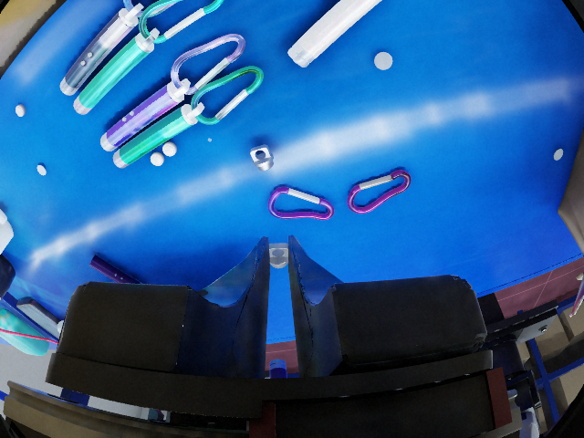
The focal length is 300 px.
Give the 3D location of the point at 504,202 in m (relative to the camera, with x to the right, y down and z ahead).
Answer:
(0.170, -0.014, 0.199)

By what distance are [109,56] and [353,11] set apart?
0.134m

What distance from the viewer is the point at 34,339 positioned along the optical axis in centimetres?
40.7

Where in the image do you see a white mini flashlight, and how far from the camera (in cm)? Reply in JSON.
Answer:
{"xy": [320, 34], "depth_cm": 12.0}

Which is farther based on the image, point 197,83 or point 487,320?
point 487,320

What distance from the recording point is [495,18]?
0.370 ft

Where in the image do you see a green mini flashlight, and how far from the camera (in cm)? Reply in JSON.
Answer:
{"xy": [167, 130], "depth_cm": 15.3}

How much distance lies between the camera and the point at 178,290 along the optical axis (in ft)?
0.116

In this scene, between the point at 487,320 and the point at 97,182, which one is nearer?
the point at 97,182

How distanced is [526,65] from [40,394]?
0.240m

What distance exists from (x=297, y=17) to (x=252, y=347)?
14.5 cm

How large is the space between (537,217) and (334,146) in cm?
20.6

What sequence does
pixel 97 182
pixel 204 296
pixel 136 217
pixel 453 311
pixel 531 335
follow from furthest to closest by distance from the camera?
pixel 531 335 > pixel 136 217 > pixel 97 182 > pixel 204 296 > pixel 453 311

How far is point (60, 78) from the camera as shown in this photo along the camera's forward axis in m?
0.137

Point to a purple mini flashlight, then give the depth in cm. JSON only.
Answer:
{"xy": [113, 134], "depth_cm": 15.4}

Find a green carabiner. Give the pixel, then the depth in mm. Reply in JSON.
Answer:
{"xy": [211, 122], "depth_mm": 158}

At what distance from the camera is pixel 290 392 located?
27mm

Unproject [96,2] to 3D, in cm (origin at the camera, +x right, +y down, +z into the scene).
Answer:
(-10.8, -11.9, 10.9)

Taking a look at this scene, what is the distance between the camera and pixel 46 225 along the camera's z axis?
22.5 centimetres

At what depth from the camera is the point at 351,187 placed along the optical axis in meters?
0.195

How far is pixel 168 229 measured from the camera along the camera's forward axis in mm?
224
